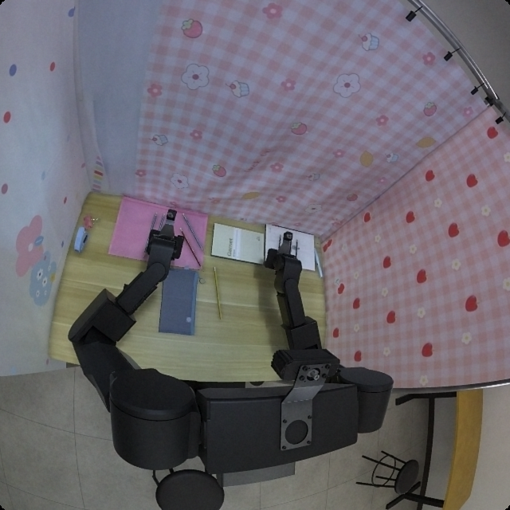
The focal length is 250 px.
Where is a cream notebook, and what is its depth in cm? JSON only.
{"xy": [236, 244], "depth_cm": 94.4}
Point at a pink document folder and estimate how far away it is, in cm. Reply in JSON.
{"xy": [136, 217], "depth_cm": 83.1}
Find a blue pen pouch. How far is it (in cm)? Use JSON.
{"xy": [180, 290], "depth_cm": 79.8}
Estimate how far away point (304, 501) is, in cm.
119.1
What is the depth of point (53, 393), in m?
0.946
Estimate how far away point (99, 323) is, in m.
0.485
